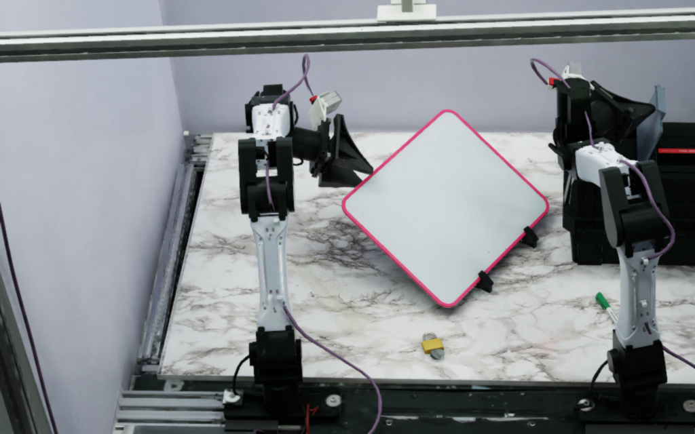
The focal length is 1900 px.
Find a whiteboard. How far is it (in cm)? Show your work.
Pixel: (455, 180)
Edge pixels: (392, 153), (500, 260)
Span in the image = √((500 - 392)² + (260 - 153)²) = 152 px
Actual span ≈ 28.1 cm
Depth = focal length × actual span / span in the image = 1900 × 28.1 / 152 = 351.2 cm
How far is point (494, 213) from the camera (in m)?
3.56
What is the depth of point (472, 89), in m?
3.81
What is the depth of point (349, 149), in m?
3.47
